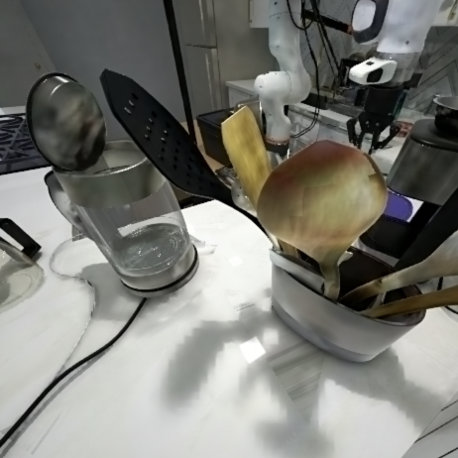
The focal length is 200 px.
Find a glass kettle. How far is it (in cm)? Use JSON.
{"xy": [141, 222], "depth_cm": 28.7}
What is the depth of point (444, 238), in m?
0.34
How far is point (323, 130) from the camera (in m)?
1.33
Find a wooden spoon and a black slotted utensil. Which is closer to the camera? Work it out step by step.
Wooden spoon: pixel (326, 175), depth ≈ 11.0 cm
Black slotted utensil: pixel (187, 178), depth ≈ 18.6 cm
Comparison: 11.0 < 18.6
Closer: wooden spoon
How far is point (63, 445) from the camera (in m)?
0.25
